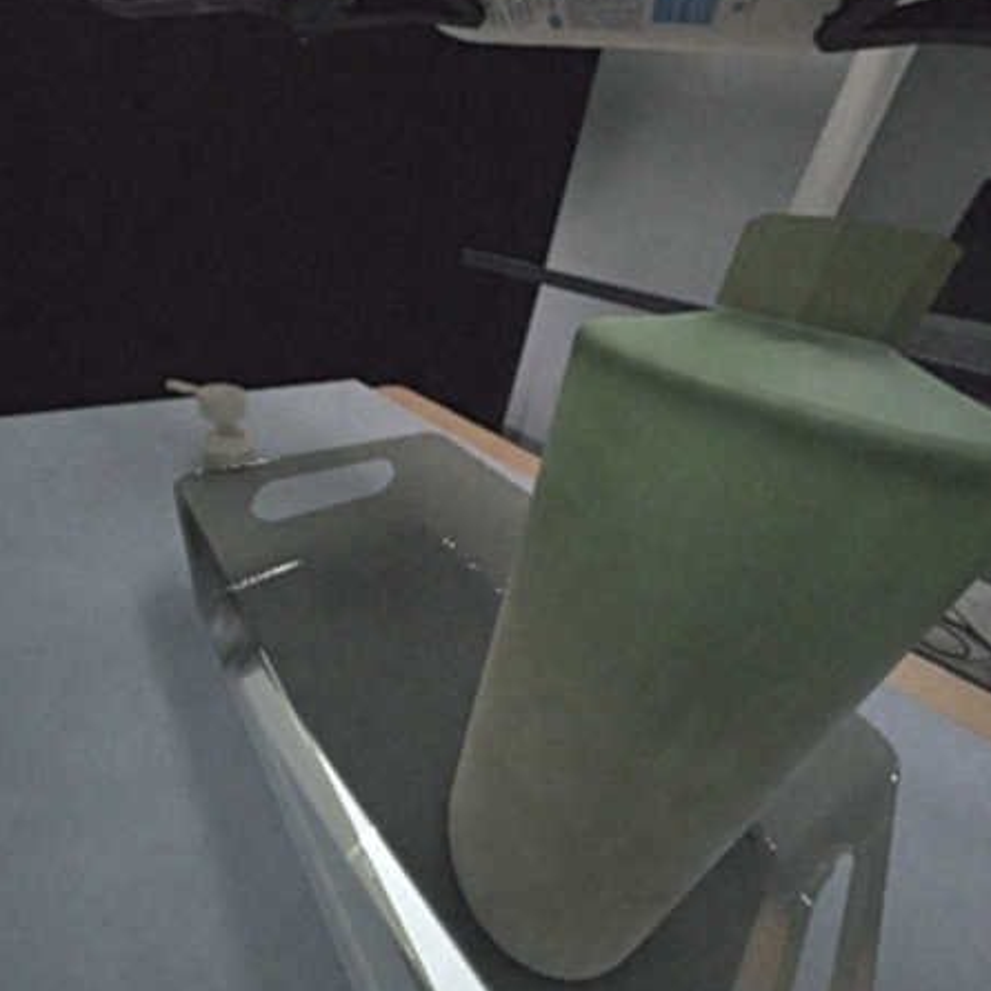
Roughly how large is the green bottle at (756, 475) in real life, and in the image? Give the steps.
Physical size ≈ 18.0 cm
Edge pixels: (448, 809), (961, 255)
Size in the image = sqrt((961 - 448)^2 + (809 - 255)^2) = 755 px
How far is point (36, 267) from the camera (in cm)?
90.5
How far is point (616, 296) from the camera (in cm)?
101.2
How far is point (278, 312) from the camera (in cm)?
119.2
